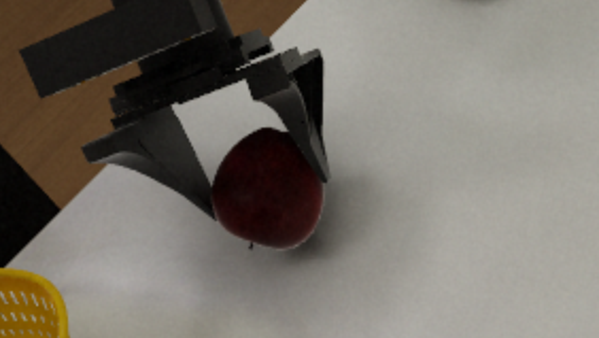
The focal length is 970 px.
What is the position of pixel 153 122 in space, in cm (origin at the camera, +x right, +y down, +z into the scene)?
(-8.7, -2.8, 58.6)

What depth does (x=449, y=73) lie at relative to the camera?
66.9 cm

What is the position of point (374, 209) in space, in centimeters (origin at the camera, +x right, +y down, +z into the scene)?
(4.9, 2.6, 62.4)

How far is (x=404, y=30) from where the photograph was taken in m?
0.701

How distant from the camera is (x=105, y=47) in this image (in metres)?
0.464

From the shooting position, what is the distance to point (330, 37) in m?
0.718

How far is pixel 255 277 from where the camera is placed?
0.620 metres

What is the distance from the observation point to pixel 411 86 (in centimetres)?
67.2

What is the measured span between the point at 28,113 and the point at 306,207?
1.413 meters

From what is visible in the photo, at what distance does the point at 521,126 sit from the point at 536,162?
30 mm

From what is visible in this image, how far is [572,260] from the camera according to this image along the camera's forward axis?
1.857 feet

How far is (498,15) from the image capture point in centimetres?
68.5
